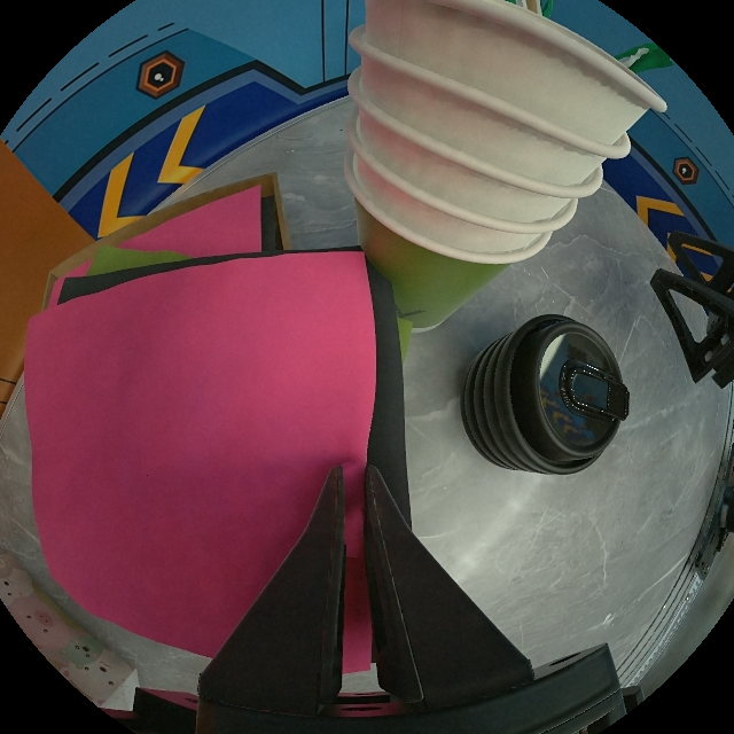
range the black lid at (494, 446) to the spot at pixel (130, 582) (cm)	19.8
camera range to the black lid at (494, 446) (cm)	15.1
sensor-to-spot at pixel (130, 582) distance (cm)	7.9
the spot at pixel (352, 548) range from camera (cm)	8.4
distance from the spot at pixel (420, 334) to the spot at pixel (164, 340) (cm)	14.8
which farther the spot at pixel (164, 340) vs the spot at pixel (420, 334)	spot at pixel (420, 334)
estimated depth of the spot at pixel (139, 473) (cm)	9.6
